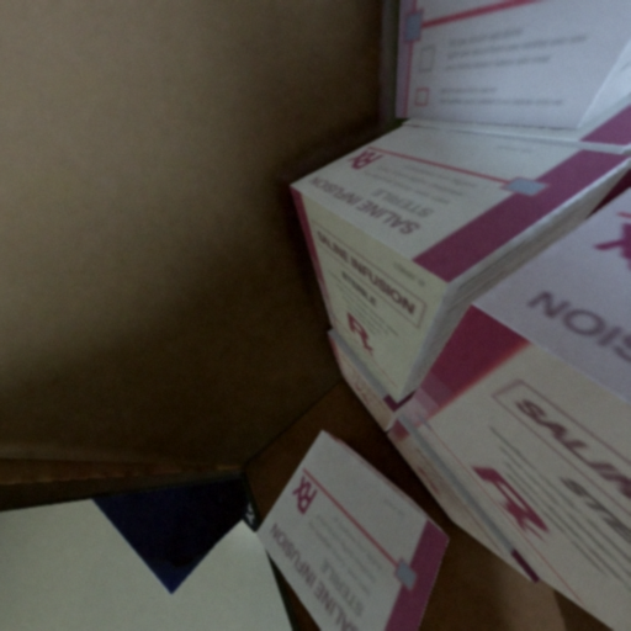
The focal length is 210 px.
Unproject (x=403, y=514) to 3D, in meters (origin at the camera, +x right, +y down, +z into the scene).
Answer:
(0.044, 0.099, 0.104)

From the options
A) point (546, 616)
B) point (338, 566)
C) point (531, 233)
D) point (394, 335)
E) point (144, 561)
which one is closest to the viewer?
point (531, 233)

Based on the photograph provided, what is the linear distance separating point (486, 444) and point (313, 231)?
96 mm

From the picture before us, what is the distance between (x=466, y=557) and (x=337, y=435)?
12.8 centimetres

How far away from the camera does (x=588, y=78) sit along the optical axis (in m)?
0.06

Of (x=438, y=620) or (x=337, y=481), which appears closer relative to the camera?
(x=337, y=481)

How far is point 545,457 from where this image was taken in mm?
44

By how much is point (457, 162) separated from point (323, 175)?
46 mm

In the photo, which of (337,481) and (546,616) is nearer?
(337,481)

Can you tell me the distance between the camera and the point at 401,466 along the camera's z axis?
201 mm

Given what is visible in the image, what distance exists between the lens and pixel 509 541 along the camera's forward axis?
9.1 cm

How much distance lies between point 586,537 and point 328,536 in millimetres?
101

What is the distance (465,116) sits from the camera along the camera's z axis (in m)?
0.08

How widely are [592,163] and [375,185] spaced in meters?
0.05

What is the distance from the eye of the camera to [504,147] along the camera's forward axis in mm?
66

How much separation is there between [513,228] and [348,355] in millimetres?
123

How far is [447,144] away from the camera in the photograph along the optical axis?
0.07 metres

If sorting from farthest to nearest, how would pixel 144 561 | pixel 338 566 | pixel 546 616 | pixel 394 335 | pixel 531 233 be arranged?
1. pixel 144 561
2. pixel 546 616
3. pixel 338 566
4. pixel 394 335
5. pixel 531 233

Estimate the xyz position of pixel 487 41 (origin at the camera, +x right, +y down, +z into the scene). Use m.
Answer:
(0.055, -0.088, 0.066)

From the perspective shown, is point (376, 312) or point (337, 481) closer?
point (376, 312)

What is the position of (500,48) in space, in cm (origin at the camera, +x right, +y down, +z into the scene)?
(5.8, -8.3, 6.5)

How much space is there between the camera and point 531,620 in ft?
0.46

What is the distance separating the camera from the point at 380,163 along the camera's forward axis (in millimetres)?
79
